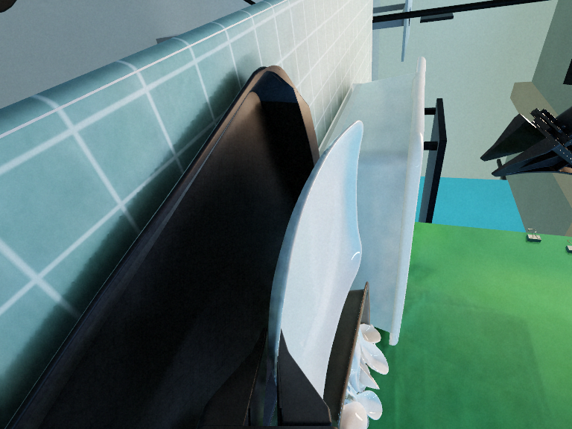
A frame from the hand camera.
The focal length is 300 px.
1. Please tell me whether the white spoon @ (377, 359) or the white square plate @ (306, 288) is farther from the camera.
The white spoon.
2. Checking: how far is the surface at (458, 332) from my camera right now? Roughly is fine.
About 72 cm.
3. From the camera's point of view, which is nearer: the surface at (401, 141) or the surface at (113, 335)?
The surface at (113, 335).
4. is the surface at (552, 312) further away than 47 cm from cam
Yes.
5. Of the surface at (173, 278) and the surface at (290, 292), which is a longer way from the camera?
The surface at (290, 292).
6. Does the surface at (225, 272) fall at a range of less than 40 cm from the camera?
Yes.
